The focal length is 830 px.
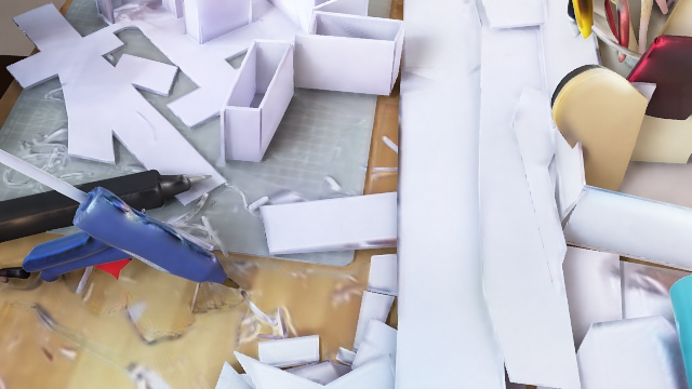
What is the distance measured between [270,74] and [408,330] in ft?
0.859

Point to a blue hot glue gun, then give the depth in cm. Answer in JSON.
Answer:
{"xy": [98, 220], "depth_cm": 52.1}

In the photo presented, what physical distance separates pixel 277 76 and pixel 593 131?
24.4cm

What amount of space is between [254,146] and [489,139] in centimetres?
18.5

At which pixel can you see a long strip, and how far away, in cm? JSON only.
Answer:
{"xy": [510, 245], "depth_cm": 58.8}

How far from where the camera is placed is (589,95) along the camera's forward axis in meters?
0.603

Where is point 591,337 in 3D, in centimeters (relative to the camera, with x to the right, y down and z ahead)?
(16.4, 9.5, 55.5)

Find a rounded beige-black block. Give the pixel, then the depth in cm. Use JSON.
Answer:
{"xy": [583, 108], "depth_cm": 61.0}

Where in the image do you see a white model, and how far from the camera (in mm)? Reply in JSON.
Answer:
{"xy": [353, 56], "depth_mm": 698}

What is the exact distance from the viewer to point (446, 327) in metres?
0.558

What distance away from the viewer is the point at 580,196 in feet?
1.969

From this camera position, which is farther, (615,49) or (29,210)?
(615,49)

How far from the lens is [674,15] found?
60.4 centimetres

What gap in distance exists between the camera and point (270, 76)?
705mm

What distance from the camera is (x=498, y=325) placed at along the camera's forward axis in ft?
1.784

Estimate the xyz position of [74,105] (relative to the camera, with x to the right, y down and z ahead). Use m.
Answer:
(-0.227, -0.074, 0.694)

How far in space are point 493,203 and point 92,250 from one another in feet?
0.931

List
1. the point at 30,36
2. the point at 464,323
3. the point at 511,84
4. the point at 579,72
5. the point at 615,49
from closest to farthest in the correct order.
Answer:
the point at 464,323 < the point at 579,72 < the point at 615,49 < the point at 511,84 < the point at 30,36

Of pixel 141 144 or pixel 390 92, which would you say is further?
pixel 390 92

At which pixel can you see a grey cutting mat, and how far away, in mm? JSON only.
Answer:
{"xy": [308, 153], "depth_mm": 682}

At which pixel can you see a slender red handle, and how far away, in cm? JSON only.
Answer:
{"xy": [623, 37], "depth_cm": 63.5}

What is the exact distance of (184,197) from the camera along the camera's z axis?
2.095 feet

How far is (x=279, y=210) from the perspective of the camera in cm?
63.7
